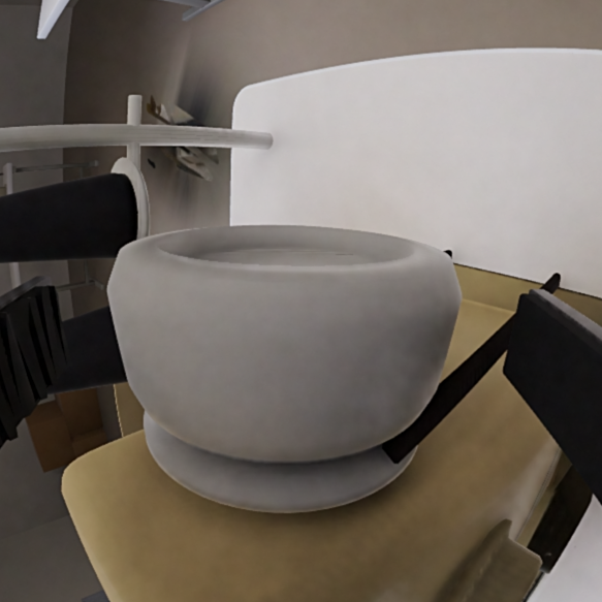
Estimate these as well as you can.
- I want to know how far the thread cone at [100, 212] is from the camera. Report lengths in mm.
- About 249 mm.
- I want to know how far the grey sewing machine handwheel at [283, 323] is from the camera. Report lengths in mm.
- About 58 mm.
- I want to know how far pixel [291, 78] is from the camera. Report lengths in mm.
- About 328 mm.
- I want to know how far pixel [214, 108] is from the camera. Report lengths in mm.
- About 1619 mm.
